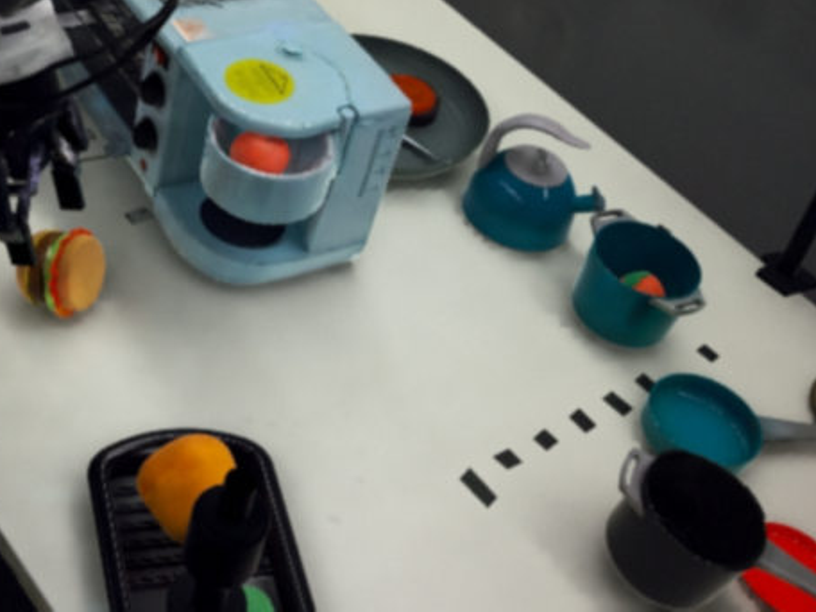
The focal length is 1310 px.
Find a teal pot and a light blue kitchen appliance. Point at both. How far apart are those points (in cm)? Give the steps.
Teal pot: at (668, 258), depth ~ 136.3 cm
Light blue kitchen appliance: at (260, 228), depth ~ 128.4 cm
Offset across the image ~ 42.3 cm
Depth offset = 136.3 - 128.4 = 7.9 cm
Distance = sqrt(offset across the image**2 + depth offset**2) = sqrt(42.3**2 + 7.9**2) = 43.0 cm
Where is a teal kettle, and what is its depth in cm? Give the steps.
Position in the image: (541, 215)
Edge pixels: (479, 159), (586, 212)
Size in pixels = sqrt((586 - 479)**2 + (212 - 159)**2) = 119 px
Actual size ~ 12.7 cm
Distance = focal length * actual size / size in pixels = 1310 * 12.7 / 119 = 139.8 cm
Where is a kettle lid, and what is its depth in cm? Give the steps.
Position in the image: (548, 172)
Edge pixels: (506, 151), (565, 180)
Size in pixels = sqrt((565 - 506)**2 + (180 - 151)**2) = 66 px
Actual size ~ 7.0 cm
Distance = focal length * actual size / size in pixels = 1310 * 7.0 / 66 = 138.9 cm
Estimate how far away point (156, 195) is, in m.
1.299
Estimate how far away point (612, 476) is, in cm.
120.0
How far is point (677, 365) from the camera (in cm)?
132.9
